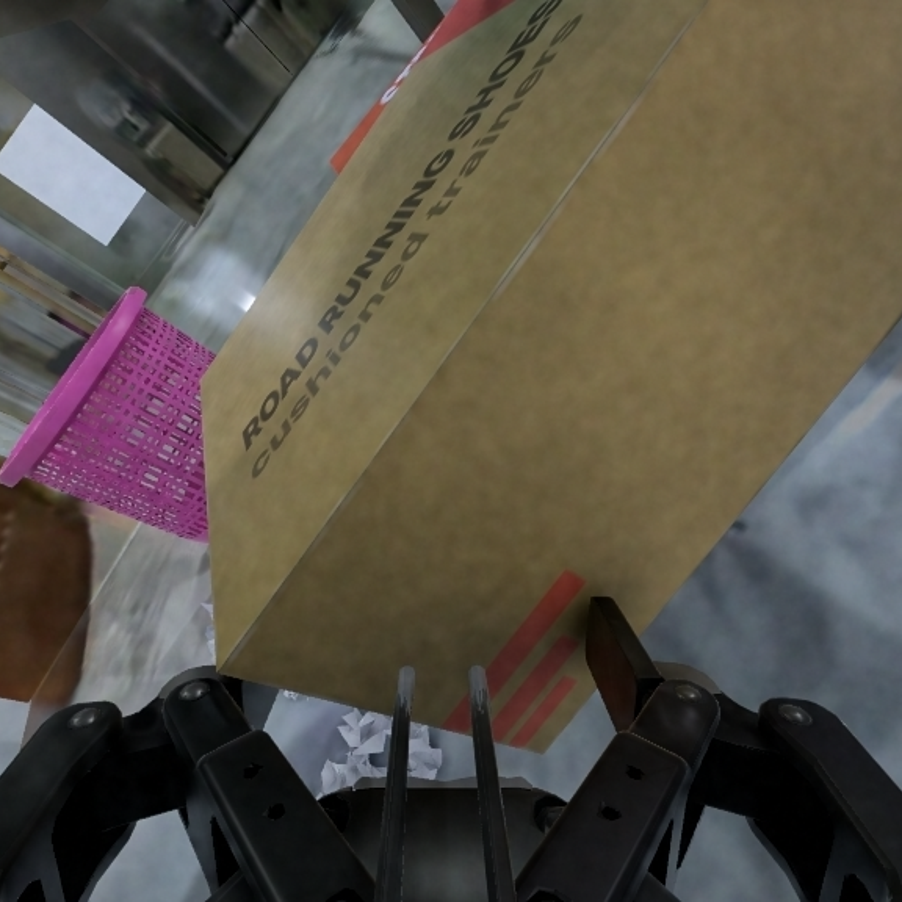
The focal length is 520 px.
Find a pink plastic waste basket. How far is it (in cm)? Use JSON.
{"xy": [35, 436], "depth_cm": 62.0}
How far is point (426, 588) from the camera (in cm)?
12.3
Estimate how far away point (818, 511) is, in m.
0.318
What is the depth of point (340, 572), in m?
0.111
